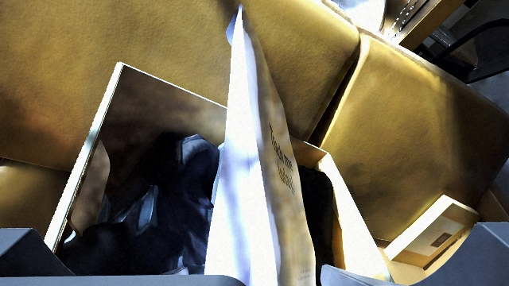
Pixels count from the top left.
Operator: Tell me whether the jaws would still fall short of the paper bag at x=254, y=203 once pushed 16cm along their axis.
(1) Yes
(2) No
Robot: (2) No
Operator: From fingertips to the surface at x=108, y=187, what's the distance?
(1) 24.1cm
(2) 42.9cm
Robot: (2) 42.9cm
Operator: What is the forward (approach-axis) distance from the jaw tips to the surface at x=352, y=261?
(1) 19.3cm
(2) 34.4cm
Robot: (1) 19.3cm
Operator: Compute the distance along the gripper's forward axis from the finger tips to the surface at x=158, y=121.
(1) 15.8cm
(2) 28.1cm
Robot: (2) 28.1cm
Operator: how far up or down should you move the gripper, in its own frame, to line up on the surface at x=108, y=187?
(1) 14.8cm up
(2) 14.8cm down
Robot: (2) 14.8cm down
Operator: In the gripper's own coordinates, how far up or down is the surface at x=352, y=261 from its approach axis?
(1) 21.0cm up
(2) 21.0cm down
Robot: (2) 21.0cm down
